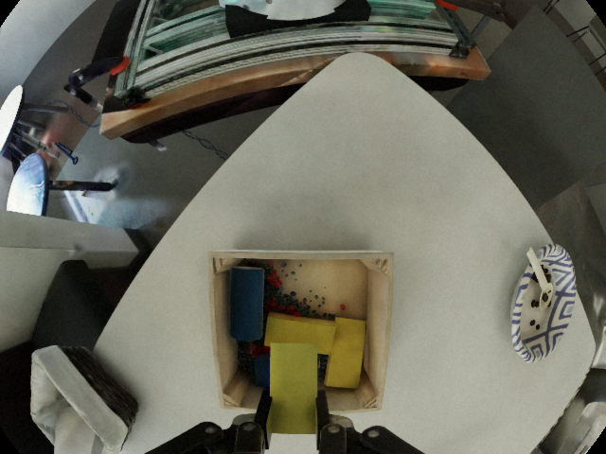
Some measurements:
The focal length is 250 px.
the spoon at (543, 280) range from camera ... 19.2 cm.
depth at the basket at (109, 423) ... 14.6 cm.
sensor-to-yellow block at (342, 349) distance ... 20.2 cm.
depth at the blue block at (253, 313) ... 19.1 cm.
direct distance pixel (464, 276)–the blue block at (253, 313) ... 21.8 cm.
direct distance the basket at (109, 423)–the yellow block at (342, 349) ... 26.3 cm.
